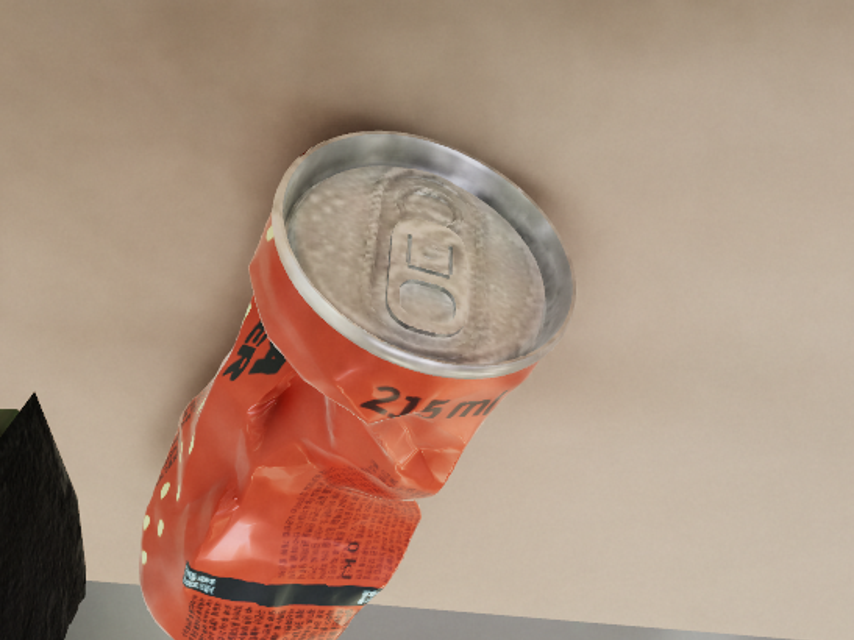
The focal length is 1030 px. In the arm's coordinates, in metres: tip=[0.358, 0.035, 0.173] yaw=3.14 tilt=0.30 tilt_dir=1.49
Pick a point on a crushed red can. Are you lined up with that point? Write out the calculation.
Crushed red can: pixel (267, 506)
Where the gripper would land: (512, 12)
Gap right in the picture ~ -0.049 m
Gap up in the picture ~ -0.088 m
Picture right, in the arm's axes = (cos(yaw), sin(yaw)) = (cos(3.14), sin(3.14)) = (-1.000, 0.002)
Picture up, in the arm's axes = (-sin(yaw), cos(yaw)) = (-0.002, -1.000)
Move = gap right * picture right + gap up * picture up = -0.049 * (-1.000, 0.002) + (-0.088) * (-0.002, -1.000) = (0.049, 0.088) m
Target = tip + move = (0.358, 0.035) + (0.049, 0.088) = (0.407, 0.123) m
Distance to move = sqrt(0.049**2 + 0.088**2) = 0.101 m
Lined up (within 0.02 m)? 0.101 >= 0.02, so no
